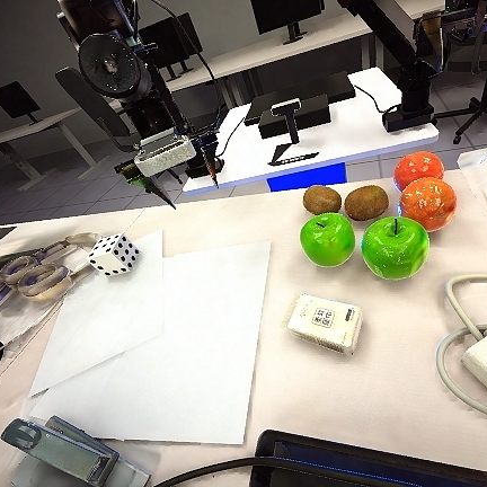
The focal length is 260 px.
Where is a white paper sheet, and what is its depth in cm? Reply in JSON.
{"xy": [212, 344], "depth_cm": 35.2}
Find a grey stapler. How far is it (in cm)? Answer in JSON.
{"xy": [63, 436], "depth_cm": 28.2}
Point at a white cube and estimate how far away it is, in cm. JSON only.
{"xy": [117, 257], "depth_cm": 49.7}
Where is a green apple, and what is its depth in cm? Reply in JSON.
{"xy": [331, 247], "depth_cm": 34.5}
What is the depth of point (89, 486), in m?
0.27
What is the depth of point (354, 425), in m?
0.25
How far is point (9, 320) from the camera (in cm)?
51.9
